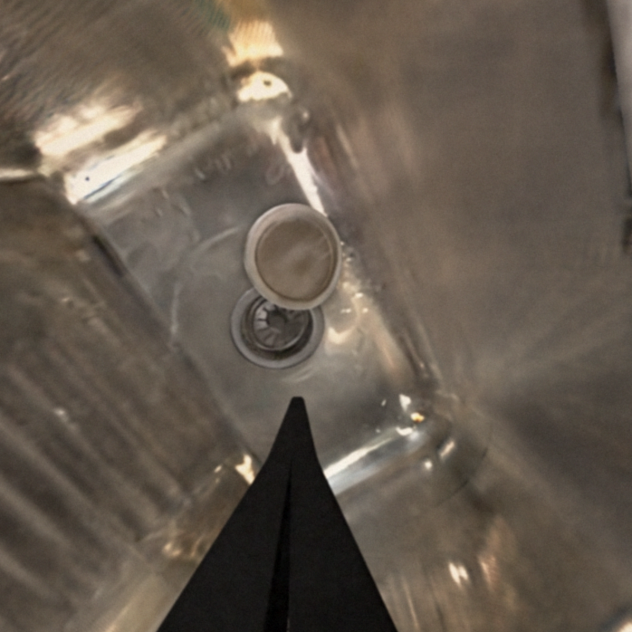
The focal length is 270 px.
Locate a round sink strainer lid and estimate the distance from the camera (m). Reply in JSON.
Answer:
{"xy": [305, 258], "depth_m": 0.260}

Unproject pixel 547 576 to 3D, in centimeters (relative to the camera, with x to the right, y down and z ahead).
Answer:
(15.3, 17.4, 17.5)

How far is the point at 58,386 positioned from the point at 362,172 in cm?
29.3

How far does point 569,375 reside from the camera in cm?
13.9

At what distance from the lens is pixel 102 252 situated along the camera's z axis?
23.3 centimetres

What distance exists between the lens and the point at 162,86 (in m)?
0.19

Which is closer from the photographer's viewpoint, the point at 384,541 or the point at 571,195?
the point at 571,195

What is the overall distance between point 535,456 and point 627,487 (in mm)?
59

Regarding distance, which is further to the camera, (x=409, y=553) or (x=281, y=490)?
(x=409, y=553)

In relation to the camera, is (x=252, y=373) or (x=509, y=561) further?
(x=252, y=373)

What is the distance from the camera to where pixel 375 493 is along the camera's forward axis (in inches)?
11.17

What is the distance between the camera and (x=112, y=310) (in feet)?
0.76

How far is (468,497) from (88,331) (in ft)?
1.18

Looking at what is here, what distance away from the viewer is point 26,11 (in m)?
0.12

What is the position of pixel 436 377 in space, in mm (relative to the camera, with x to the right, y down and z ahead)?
(132, 68, 293)

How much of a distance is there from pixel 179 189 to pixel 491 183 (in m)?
0.23

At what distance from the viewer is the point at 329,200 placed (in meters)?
0.26

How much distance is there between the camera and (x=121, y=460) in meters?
0.21
